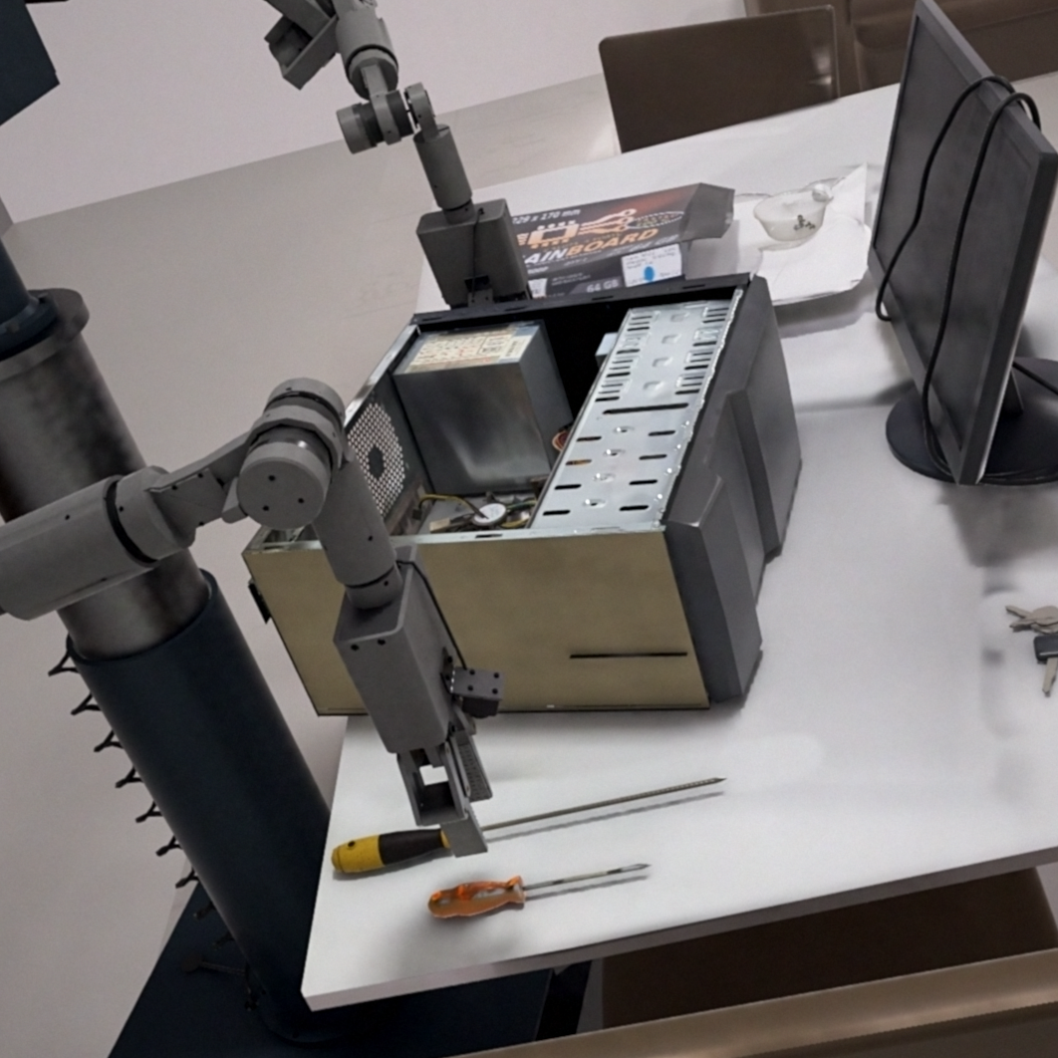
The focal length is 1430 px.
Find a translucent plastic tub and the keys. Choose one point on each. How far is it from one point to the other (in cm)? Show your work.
Translucent plastic tub: at (783, 211), depth ~ 181.4 cm
Keys: at (1053, 622), depth ~ 114.0 cm
Difference across the image ~ 49.2 cm
Depth difference = 181.4 - 114.0 = 67.4 cm
Total distance = sqrt(difference across the image**2 + depth difference**2) = sqrt(49.2**2 + 67.4**2) = 83.4 cm
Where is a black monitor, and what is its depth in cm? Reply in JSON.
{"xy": [939, 301], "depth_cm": 128.9}
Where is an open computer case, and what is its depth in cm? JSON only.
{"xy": [623, 397], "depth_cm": 127.7}
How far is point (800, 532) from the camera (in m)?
1.334
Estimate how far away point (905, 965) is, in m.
1.256
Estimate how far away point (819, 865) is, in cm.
100.1
